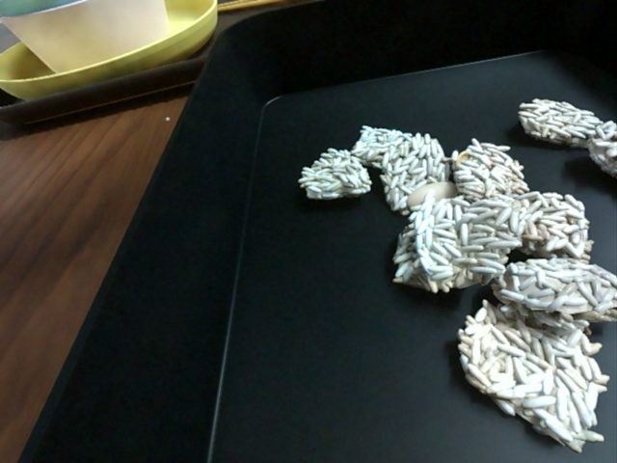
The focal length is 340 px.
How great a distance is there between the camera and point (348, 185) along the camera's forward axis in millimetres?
120

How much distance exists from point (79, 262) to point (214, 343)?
0.268 ft

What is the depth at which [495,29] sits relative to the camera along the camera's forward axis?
6.92 inches

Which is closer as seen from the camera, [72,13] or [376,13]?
[376,13]

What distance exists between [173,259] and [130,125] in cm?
16.7

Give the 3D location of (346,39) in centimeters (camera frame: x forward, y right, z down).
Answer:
(17.9, 2.0, -10.2)

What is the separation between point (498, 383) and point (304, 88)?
0.569ft

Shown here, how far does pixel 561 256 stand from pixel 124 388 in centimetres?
10.7

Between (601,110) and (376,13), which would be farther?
(376,13)

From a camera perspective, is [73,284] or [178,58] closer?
[73,284]

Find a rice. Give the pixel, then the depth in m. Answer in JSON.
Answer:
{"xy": [521, 377], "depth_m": 0.074}

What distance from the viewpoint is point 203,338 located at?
0.294 ft

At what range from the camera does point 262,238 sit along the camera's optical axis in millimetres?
124

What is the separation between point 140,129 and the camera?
0.21m

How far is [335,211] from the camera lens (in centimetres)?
12.6

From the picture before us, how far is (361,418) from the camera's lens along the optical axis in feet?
0.26

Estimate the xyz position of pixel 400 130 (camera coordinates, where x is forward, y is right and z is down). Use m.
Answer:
(0.153, 0.042, -0.046)

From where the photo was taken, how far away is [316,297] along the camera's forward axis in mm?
103
